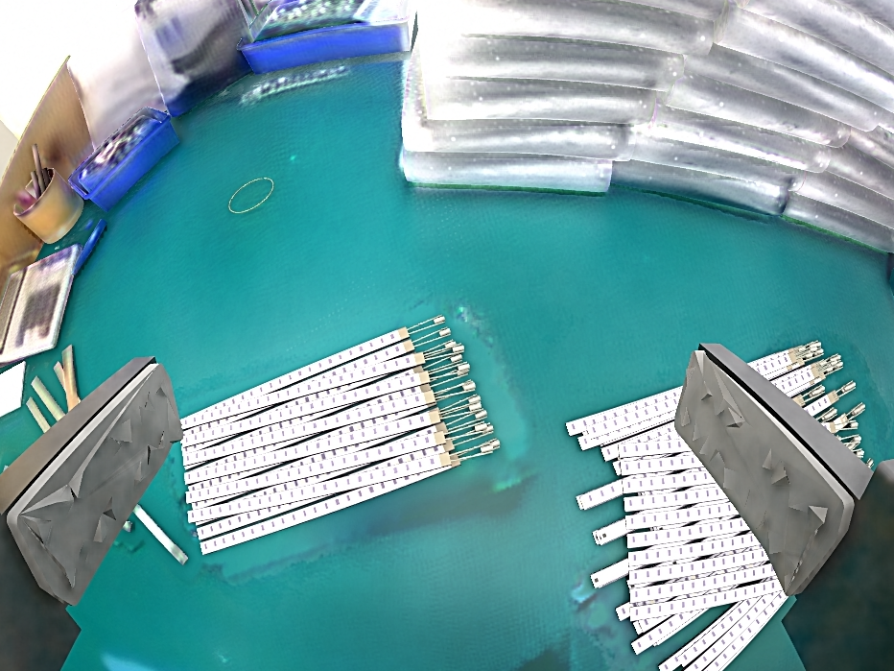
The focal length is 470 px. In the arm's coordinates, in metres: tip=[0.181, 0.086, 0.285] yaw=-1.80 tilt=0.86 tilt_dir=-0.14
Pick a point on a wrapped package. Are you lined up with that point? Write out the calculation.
Wrapped package: at (491, 59)
Spot straight below the gripper: (468, 524)
Offset right in the picture: about 0.046 m
Offset up in the picture: about 0.320 m
Picture right, in the arm's axes = (cos(yaw), sin(yaw)) = (cos(-1.80), sin(-1.80)) = (-0.227, -0.974)
Picture up, in the arm's axes = (-sin(yaw), cos(yaw)) = (0.974, -0.227)
Move = offset right * picture right + offset up * picture up = 0.046 * (-0.227, -0.974) + 0.320 * (0.974, -0.227) = (0.301, -0.117) m
Goal = tip + move = (0.181, 0.086) + (0.301, -0.117) = (0.482, -0.031) m
Length of the move = sqrt(0.301^2 + (-0.117)^2) = 0.323 m
Lined up (within 0.02 m)? 0.323 >= 0.02, so no
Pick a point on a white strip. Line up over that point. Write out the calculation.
White strip: at (429, 438)
Spot straight below the gripper: (468, 524)
Offset right in the picture: about -0.027 m
Offset up in the picture: about 0.066 m
Picture right, in the arm's axes = (cos(yaw), sin(yaw)) = (cos(-1.80), sin(-1.80)) = (-0.227, -0.974)
Picture up, in the arm's axes = (-sin(yaw), cos(yaw)) = (0.974, -0.227)
Move = offset right * picture right + offset up * picture up = -0.027 * (-0.227, -0.974) + 0.066 * (0.974, -0.227) = (0.070, 0.011) m
Goal = tip + move = (0.181, 0.086) + (0.070, 0.011) = (0.251, 0.097) m
Length of the move = sqrt(0.070^2 + 0.011^2) = 0.071 m
Lined up before moving (within 0.02 m)? 0.071 >= 0.02, so no
